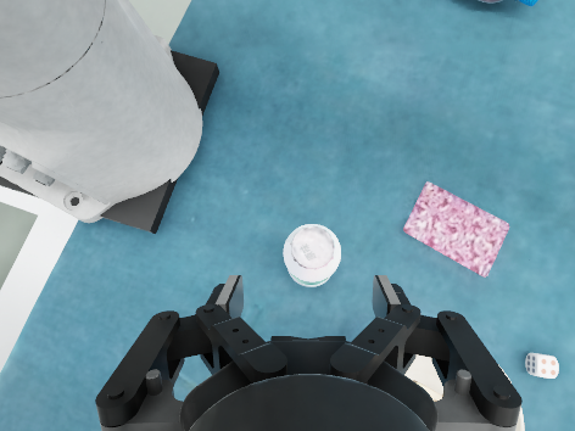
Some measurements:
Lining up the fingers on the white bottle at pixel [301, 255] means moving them 0.00 m to the left and 0.02 m up.
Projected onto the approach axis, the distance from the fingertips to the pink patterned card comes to 0.13 m.
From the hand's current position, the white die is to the right.
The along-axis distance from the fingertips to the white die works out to 0.05 m.
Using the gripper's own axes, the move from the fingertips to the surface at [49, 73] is 0.13 m to the left, 0.12 m up and 0.01 m forward.
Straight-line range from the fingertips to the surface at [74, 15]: 0.19 m.
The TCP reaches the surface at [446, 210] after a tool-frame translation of 0.13 m to the right, 0.01 m up and 0.13 m forward.
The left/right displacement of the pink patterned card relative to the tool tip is 0.13 m to the right.
